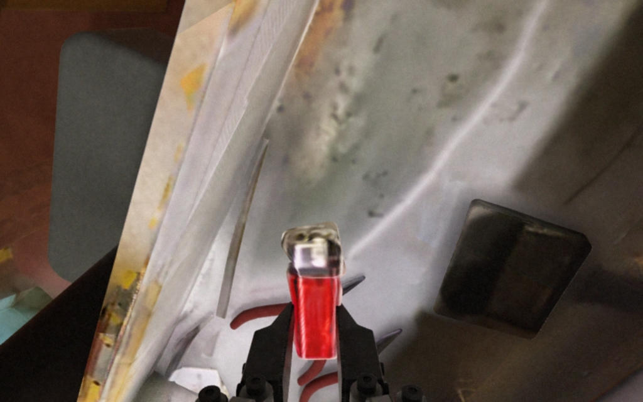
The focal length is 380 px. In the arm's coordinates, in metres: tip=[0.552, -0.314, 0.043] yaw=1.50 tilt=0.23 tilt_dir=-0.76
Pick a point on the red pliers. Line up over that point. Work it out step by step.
Red pliers: at (247, 313)
Where the gripper would land: (336, 214)
Error right in the picture ≈ -0.071 m
Error up in the picture ≈ -0.094 m
Picture right, in the arm's axes = (cos(yaw), sin(yaw)) = (cos(1.50), sin(1.50)) = (0.071, 0.997)
Picture up, in the arm's axes = (-sin(yaw), cos(yaw)) = (-0.997, 0.071)
Move = error right × picture right + error up × picture up = -0.071 × (0.071, 0.997) + (-0.094) × (-0.997, 0.071) = (0.089, -0.077) m
Target = tip + move = (0.552, -0.314) + (0.089, -0.077) = (0.641, -0.391) m
Distance to move = √(0.089² + (-0.077)²) = 0.118 m
Already lined up (within 0.02 m)? 0.118 ≥ 0.02, so no
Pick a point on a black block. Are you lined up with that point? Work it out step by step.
Black block: at (505, 252)
Where the gripper would land: (336, 214)
Error right in the picture ≈ 0.103 m
Error up in the picture ≈ -0.003 m
Picture right, in the arm's axes = (cos(yaw), sin(yaw)) = (cos(1.50), sin(1.50)) = (0.071, 0.997)
Picture up, in the arm's axes = (-sin(yaw), cos(yaw)) = (-0.997, 0.071)
Move = error right × picture right + error up × picture up = 0.103 × (0.071, 0.997) + (-0.003) × (-0.997, 0.071) = (0.010, 0.102) m
Target = tip + move = (0.552, -0.314) + (0.010, 0.102) = (0.562, -0.212) m
Distance to move = √(0.010² + 0.102²) = 0.102 m
Lined up (within 0.02 m)? 0.102 ≥ 0.02, so no
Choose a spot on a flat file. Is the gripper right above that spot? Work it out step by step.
Flat file: at (238, 231)
Where the gripper would land: (336, 214)
Error right in the picture ≈ -0.074 m
Error up in the picture ≈ -0.022 m
Picture right, in the arm's axes = (cos(yaw), sin(yaw)) = (cos(1.50), sin(1.50)) = (0.071, 0.997)
Picture up, in the arm's axes = (-sin(yaw), cos(yaw)) = (-0.997, 0.071)
Move = error right × picture right + error up × picture up = -0.074 × (0.071, 0.997) + (-0.022) × (-0.997, 0.071) = (0.017, -0.075) m
Target = tip + move = (0.552, -0.314) + (0.017, -0.075) = (0.569, -0.389) m
Distance to move = √(0.017² + (-0.075)²) = 0.077 m
Lined up (within 0.02 m)? 0.077 ≥ 0.02, so no
